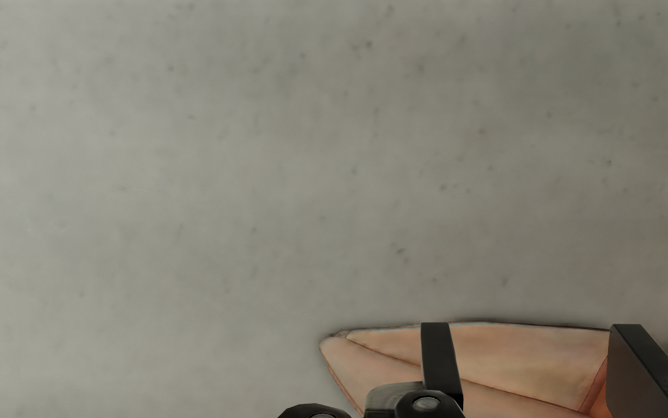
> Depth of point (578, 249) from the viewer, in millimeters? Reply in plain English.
The camera is separated from point (578, 249) by 307 millimeters.
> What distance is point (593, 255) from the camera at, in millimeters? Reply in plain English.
Point (593, 255) is at a depth of 308 millimeters.
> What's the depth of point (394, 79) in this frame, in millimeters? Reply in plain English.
The range from the camera to point (394, 79) is 274 millimeters.
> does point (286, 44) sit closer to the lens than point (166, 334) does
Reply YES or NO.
YES.
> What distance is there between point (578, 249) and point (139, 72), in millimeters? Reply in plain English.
Going straight from point (578, 249) to point (139, 72) covers 200 millimeters.
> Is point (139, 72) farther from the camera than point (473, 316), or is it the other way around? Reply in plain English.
Checking point (139, 72) against point (473, 316), the farther from the camera turns out to be point (473, 316).
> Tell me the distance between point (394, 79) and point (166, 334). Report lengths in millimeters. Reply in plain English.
As the crow flies, point (394, 79) to point (166, 334) is 170 millimeters.
